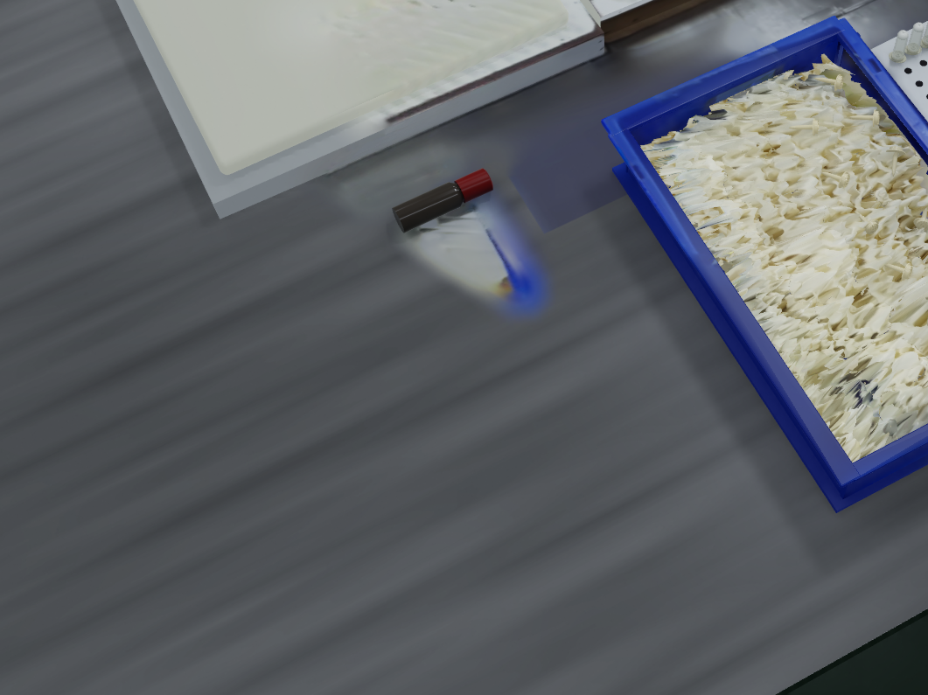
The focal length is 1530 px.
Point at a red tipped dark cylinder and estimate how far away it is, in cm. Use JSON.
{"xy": [417, 207], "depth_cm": 194.1}
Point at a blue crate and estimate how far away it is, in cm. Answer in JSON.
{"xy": [711, 288], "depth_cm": 179.1}
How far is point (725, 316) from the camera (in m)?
1.87
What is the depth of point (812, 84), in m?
1.99
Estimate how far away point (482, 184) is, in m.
1.96
